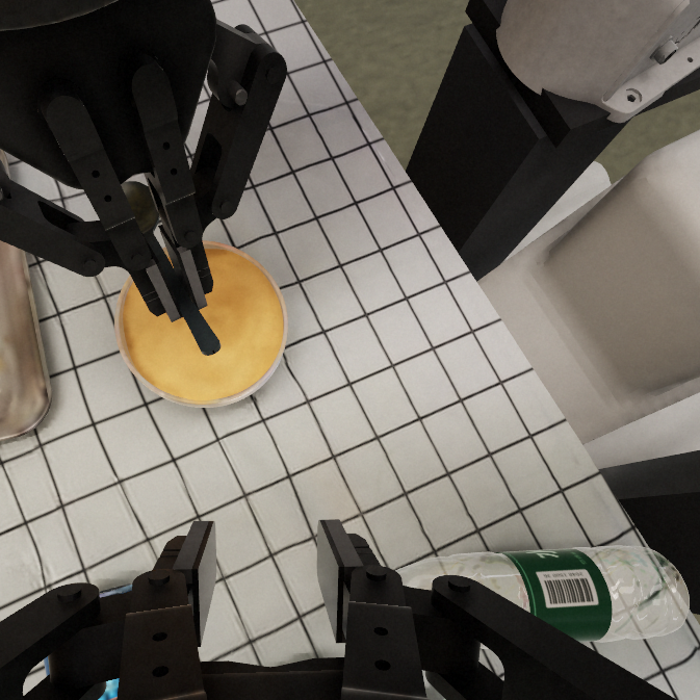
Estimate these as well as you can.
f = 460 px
Looking through the camera, the point at [299, 481] is about 13 inches away.
Of the point at [395, 508] and the point at [84, 591], the lower depth value goes to the point at [84, 591].
The point at [513, 2] appears at a camera distance of 20 inches.
Ranking the point at [674, 5] and the point at [378, 365] by depth, the farther comes out as the point at [674, 5].
